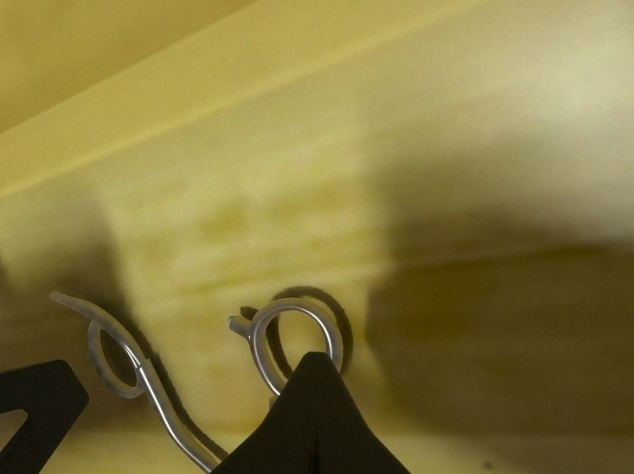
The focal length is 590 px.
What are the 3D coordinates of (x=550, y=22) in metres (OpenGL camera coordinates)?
(0.040, 0.037, -0.102)

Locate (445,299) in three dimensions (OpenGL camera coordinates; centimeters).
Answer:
(2.7, -1.3, -12.7)

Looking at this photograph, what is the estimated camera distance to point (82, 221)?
0.180 metres

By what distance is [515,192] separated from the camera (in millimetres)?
113

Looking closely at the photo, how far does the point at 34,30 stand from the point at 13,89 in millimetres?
22

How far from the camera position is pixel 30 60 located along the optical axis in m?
0.171

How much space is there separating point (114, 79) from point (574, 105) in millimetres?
114

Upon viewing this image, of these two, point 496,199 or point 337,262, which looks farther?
point 337,262

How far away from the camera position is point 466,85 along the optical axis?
11.2 cm

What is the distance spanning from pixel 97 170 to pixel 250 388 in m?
0.076

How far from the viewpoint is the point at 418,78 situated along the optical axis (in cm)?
11.6

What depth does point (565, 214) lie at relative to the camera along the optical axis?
0.360 feet

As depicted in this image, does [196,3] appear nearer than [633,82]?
No

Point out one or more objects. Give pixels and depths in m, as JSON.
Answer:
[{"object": "silver scissors", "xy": [119, 333], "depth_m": 0.177}]

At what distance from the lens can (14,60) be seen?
0.573 feet

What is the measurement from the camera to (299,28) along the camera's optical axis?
0.412ft

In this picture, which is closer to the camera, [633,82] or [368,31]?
[633,82]

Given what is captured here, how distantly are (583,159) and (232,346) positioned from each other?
0.101 meters
